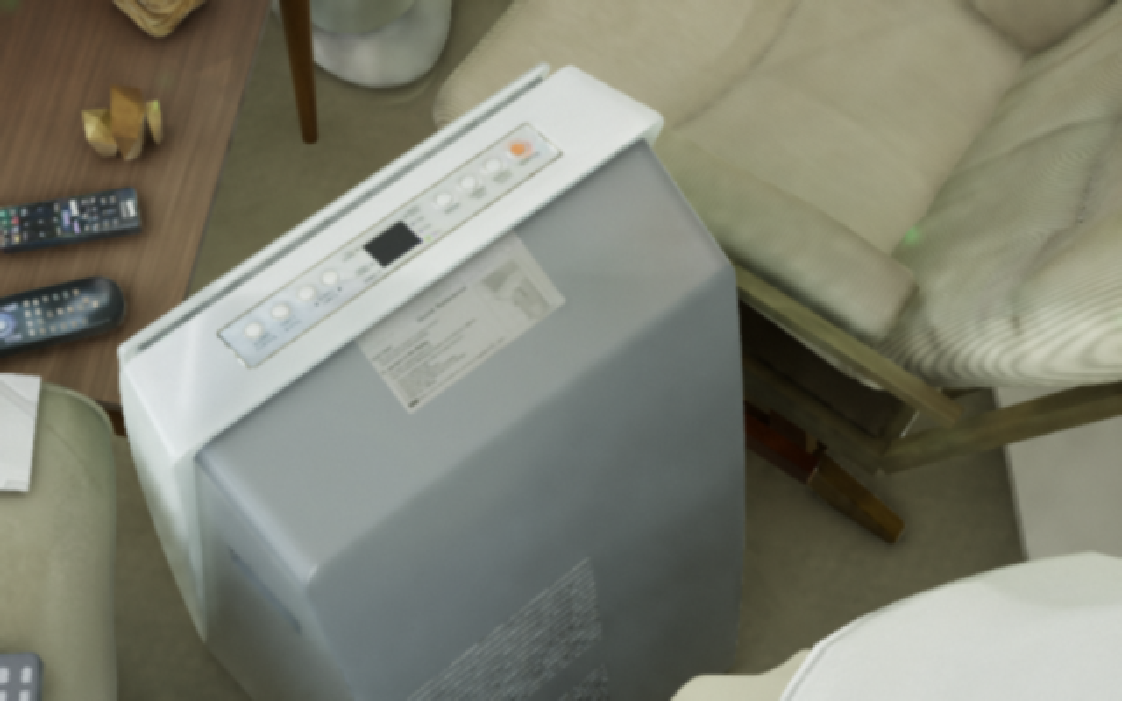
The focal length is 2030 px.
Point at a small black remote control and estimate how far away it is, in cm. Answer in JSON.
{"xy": [74, 219], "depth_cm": 188.2}
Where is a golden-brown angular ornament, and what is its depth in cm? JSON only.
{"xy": [102, 123], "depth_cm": 188.6}
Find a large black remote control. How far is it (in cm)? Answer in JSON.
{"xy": [53, 319], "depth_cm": 183.1}
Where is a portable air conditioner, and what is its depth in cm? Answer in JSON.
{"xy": [482, 372], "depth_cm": 160.5}
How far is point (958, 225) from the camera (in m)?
1.973
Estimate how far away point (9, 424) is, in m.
1.674
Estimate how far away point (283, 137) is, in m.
2.628
